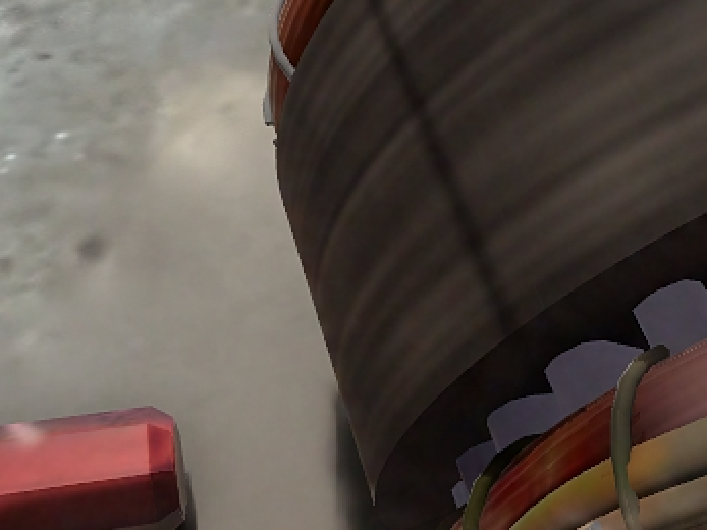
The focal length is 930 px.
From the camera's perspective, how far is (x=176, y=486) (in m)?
0.147

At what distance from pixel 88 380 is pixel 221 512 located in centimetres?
3.5

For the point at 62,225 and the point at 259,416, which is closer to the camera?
the point at 259,416

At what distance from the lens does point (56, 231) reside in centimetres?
19.0

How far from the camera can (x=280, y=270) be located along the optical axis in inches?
7.35

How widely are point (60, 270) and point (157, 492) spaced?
59 millimetres

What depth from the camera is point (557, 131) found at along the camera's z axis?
82mm

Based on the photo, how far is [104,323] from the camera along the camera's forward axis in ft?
0.588

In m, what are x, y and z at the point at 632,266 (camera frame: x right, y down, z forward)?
(0.023, 0.000, 0.076)

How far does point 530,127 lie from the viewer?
8.4 centimetres

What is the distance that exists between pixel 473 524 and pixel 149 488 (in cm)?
7.2

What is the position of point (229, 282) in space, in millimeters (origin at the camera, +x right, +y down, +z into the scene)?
(-24, 3, 185)

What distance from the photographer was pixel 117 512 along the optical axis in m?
0.144

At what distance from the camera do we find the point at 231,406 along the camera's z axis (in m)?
0.170

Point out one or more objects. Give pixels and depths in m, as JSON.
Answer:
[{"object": "copper wound stator", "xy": [626, 147], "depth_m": 0.077}]
